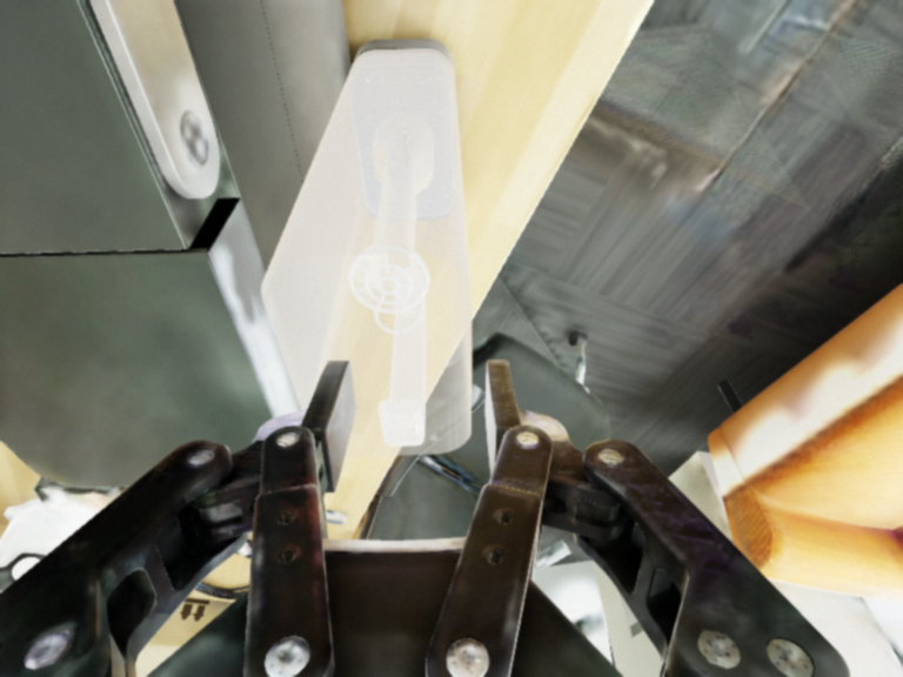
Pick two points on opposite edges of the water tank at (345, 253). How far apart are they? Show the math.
True span ≈ 7.0 cm
Endpoints: (272, 256), (467, 250)
Apparent span = √((467 - 272)² + (256 - 250)²) = 195 px
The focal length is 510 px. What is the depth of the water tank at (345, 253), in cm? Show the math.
Distance from the camera = focal length · true span / apparent span = 510 · 7.0 / 195 = 18.3 cm
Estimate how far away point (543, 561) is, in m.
1.103
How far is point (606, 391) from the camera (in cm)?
180.5
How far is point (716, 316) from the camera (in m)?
1.572
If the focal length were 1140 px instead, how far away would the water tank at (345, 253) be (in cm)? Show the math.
Distance from the camera = focal length · true span / apparent span = 1140 · 7.0 / 195 = 40.9 cm
